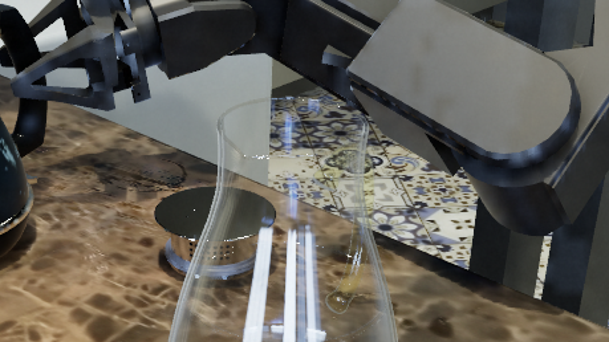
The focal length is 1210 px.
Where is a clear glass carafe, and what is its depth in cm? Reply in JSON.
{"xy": [312, 340], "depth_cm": 65.7}
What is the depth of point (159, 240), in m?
0.946
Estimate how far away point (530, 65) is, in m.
0.808
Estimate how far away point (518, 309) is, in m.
0.855
